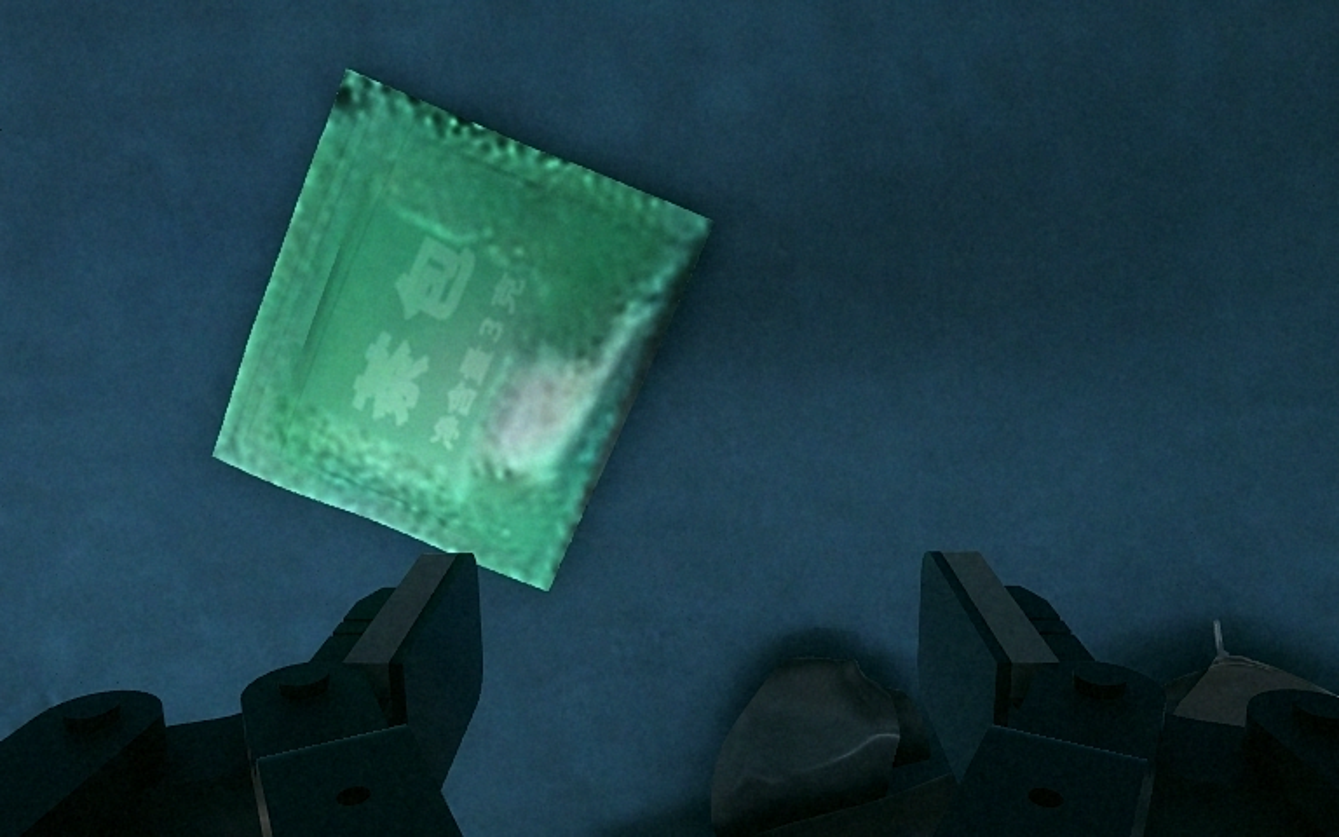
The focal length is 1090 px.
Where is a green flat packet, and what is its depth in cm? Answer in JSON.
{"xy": [502, 398], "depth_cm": 24.5}
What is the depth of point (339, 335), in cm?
24.8
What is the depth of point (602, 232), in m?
0.241
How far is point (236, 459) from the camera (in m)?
0.260
